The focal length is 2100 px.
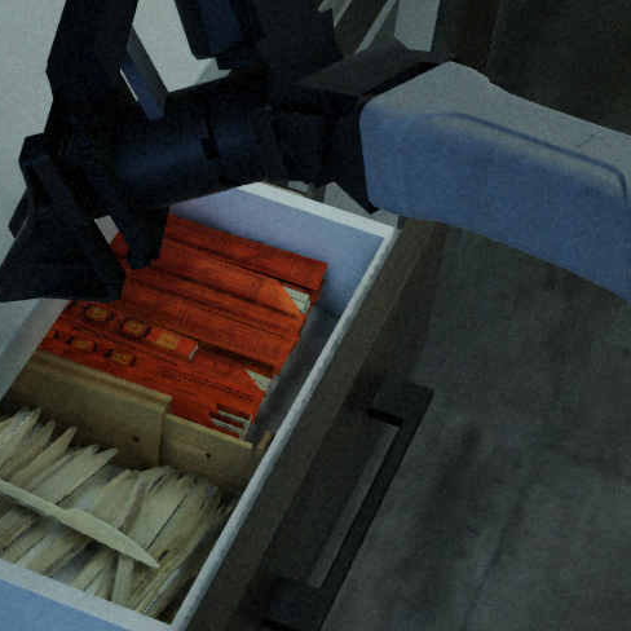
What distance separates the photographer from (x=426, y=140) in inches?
36.85

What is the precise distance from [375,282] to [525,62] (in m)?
1.58

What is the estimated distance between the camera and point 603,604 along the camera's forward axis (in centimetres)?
221.6

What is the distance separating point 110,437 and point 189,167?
0.31 meters

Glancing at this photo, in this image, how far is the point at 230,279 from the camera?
141.6cm

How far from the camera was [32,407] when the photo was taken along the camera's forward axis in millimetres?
1333

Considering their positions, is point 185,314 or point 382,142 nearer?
point 382,142

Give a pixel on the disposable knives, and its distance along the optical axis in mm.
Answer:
[26, 438], 1313 mm

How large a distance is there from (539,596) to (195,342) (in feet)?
3.02

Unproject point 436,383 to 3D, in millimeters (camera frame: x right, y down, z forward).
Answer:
(139, 78, 2417)

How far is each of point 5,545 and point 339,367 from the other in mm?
228

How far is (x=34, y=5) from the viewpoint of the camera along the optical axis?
1.43 meters

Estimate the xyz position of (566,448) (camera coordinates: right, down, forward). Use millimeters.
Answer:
(281, 148, 2367)

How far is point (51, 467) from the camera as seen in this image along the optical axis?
4.287ft

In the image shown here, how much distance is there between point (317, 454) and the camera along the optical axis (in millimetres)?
1229

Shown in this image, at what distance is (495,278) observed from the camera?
255.2cm
